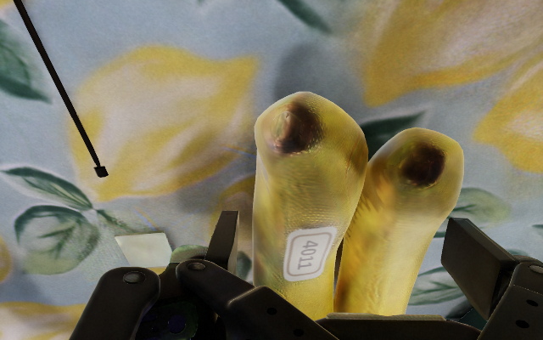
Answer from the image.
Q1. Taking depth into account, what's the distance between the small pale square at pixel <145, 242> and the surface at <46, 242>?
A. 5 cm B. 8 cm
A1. A

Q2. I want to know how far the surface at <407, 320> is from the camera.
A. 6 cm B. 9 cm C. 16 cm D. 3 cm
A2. B

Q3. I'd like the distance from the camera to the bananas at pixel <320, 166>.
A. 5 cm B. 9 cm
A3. B

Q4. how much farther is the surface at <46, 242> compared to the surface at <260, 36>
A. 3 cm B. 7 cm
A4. B

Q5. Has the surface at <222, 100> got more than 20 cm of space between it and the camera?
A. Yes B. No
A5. B

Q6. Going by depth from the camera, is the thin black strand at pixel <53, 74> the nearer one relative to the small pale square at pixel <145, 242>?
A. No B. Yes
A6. B

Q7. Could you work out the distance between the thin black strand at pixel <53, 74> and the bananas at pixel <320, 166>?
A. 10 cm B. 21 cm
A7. A

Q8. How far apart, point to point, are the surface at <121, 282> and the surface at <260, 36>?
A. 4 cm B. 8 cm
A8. B

